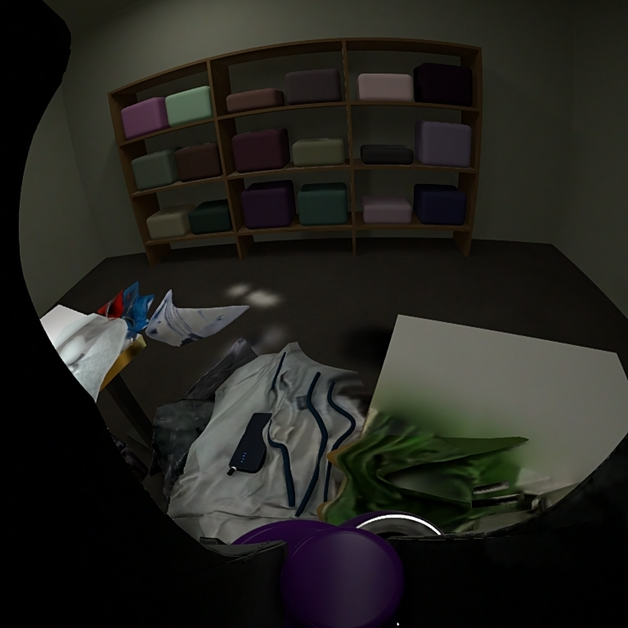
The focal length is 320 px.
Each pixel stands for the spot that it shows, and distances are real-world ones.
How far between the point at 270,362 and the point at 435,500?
0.570 metres

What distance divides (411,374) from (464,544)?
59.6cm

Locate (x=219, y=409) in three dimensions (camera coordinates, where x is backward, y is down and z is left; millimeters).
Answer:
(-764, 243, 241)

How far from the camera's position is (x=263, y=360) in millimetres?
901

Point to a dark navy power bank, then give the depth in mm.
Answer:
(250, 440), 594 mm

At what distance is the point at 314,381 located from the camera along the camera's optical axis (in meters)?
0.659

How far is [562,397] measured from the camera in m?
0.494

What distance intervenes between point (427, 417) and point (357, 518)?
398 mm

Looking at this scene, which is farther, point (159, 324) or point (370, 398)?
point (159, 324)

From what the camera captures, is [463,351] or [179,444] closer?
[463,351]

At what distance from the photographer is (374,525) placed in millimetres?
143

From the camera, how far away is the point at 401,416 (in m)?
0.524

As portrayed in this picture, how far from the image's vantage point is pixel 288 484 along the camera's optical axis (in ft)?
1.577

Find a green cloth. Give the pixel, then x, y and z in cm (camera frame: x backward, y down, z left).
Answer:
(370, 486), at (-41.5, 25.3, -8.2)

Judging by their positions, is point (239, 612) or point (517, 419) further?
point (517, 419)

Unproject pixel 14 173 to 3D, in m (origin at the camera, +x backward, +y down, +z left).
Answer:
(-0.009, -0.007, 0.015)

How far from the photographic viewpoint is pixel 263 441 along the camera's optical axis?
1.919 feet

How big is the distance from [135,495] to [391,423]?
0.549m

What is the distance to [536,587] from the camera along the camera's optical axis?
2.0 centimetres
